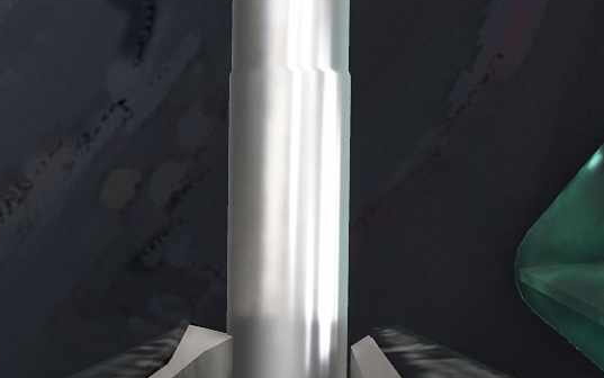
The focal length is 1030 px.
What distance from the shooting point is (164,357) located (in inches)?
2.74

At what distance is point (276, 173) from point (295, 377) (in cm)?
1.7

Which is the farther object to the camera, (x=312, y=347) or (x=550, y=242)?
(x=550, y=242)

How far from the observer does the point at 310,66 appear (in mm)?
84

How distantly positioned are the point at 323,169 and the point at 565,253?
0.165 m

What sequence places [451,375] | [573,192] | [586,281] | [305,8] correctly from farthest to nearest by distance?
[573,192] → [586,281] → [305,8] → [451,375]

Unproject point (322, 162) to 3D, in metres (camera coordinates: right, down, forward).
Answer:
(0.002, -0.002, 0.084)

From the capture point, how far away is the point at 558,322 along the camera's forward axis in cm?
23.8

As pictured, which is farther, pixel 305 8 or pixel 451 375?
pixel 305 8

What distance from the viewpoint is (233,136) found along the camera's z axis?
8.6 cm

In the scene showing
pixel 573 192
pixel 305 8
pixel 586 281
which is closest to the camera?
pixel 305 8

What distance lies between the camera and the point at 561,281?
211mm

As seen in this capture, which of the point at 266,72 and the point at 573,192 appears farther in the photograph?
the point at 573,192

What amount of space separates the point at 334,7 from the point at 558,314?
0.553 ft

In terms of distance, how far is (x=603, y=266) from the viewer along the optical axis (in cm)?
22.9

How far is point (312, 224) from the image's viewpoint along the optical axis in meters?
0.084

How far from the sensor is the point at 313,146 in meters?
0.084

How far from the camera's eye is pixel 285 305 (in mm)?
84

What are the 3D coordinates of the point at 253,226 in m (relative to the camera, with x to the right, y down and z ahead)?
(-0.004, 0.003, 0.084)

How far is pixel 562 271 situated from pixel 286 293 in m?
0.154

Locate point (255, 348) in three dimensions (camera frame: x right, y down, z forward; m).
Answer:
(-0.004, 0.013, 0.085)
